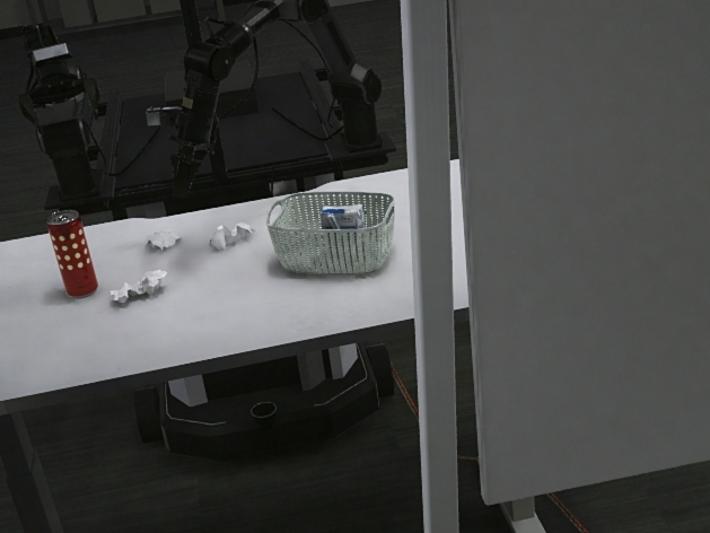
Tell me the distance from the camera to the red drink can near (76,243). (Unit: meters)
Approximately 1.69 m.
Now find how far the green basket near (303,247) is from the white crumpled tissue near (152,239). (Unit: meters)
Roughly 0.35 m in a straight line.
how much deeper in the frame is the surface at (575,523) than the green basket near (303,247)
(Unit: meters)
Looks like 0.47 m.
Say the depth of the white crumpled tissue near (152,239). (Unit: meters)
That's 1.87 m.
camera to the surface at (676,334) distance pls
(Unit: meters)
Depth: 0.78 m.
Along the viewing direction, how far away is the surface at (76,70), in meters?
Estimated at 2.23 m.
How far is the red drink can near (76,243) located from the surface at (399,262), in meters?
My estimate is 0.55 m.
